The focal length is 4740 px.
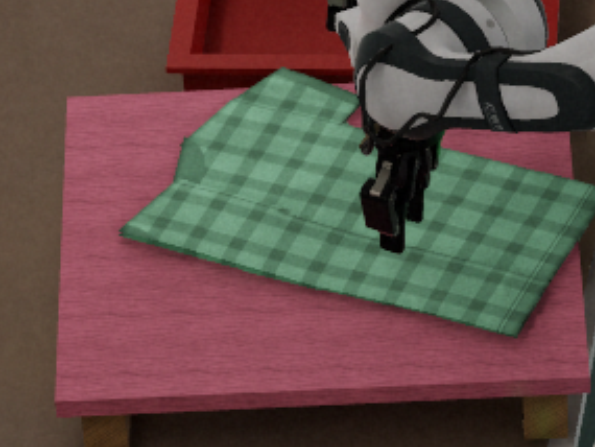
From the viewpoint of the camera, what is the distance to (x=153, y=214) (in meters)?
4.44

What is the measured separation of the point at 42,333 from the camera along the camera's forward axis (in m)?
4.49

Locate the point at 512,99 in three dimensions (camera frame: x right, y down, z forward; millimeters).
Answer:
(176, -102, 3877)

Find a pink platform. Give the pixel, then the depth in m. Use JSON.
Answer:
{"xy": [232, 339], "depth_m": 4.325}

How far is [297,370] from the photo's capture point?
168.86 inches

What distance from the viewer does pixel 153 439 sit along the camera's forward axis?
436.8 centimetres

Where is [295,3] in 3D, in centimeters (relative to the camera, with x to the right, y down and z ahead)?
(-0.2, -22.5, 483.1)

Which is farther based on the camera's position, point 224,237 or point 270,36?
point 270,36

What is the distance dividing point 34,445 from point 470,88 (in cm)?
68.5

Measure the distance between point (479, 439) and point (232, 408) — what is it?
235mm

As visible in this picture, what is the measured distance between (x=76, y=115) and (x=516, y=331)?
1.754ft

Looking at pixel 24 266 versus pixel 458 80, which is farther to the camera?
pixel 24 266

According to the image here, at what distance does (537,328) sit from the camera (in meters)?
4.31

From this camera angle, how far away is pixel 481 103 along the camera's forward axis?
3899 mm

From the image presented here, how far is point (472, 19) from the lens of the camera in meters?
3.98

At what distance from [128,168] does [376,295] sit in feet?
1.02

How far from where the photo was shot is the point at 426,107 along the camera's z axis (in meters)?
3.94
